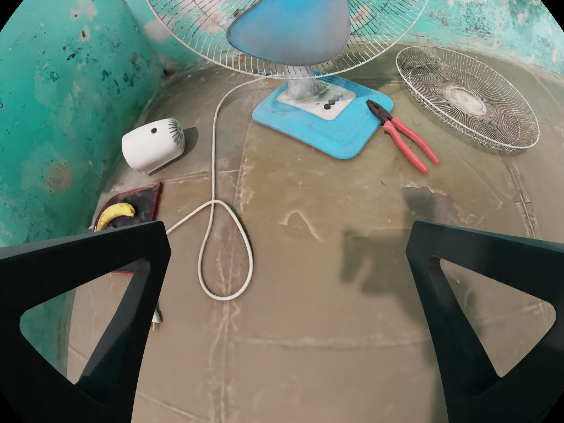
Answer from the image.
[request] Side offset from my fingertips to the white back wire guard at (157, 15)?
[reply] Left 14.8 centimetres.
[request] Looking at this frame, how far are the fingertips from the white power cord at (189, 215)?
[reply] 38.8 centimetres.
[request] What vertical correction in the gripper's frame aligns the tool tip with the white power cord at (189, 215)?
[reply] Down 14.7 centimetres.
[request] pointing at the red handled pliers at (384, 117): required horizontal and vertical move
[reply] Right 19.6 centimetres and up 3.7 centimetres.
